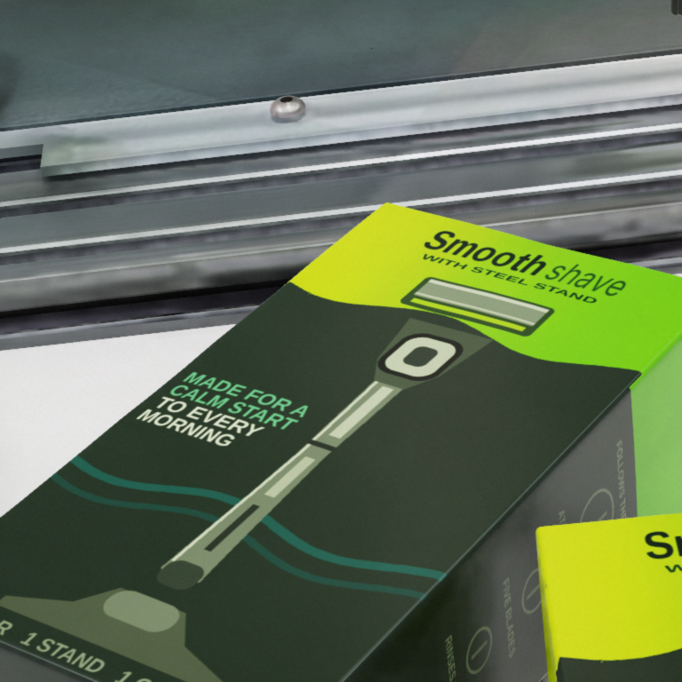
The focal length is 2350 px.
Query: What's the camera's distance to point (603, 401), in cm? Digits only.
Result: 51.5
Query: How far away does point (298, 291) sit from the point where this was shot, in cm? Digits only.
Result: 56.8
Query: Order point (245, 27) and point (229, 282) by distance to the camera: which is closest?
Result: point (229, 282)
